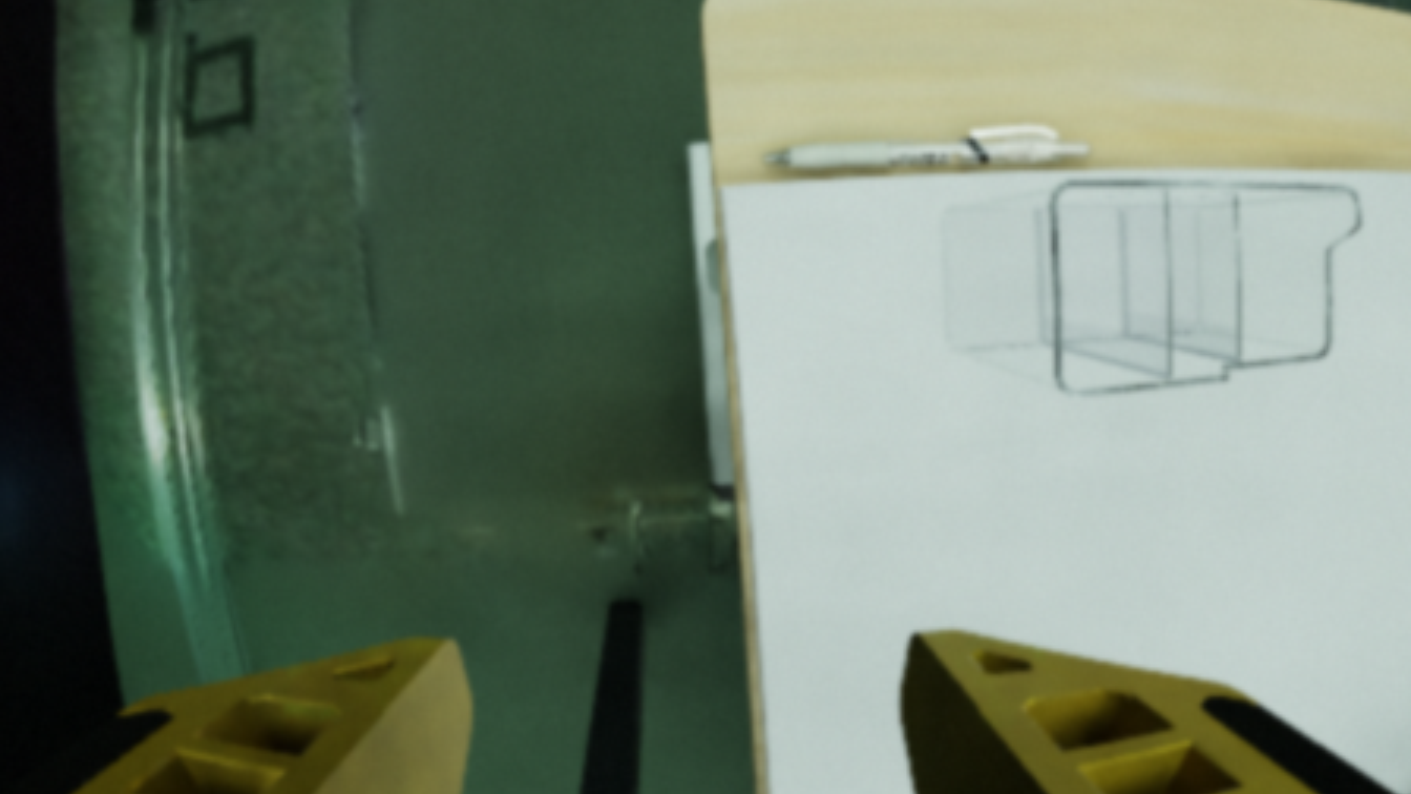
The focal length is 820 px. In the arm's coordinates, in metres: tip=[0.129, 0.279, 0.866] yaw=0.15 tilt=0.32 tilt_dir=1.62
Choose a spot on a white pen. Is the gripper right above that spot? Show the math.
White pen: pixel (971, 152)
Where the gripper would land: (666, 302)
Error right in the picture ≈ 0.126 m
Error up in the picture ≈ 0.090 m
Picture right, in the arm's axes = (cos(yaw), sin(yaw)) = (cos(0.15), sin(0.15)) = (0.989, 0.149)
Picture up, in the arm's axes = (-sin(yaw), cos(yaw)) = (-0.149, 0.989)
Move = error right * picture right + error up * picture up = 0.126 * (0.989, 0.149) + 0.090 * (-0.149, 0.989) = (0.111, 0.108) m
Goal = tip + move = (0.129, 0.279) + (0.111, 0.108) = (0.240, 0.387) m
Distance to move = sqrt(0.111^2 + 0.108^2) = 0.155 m
Lined up (within 0.02 m)? 0.155 >= 0.02, so no
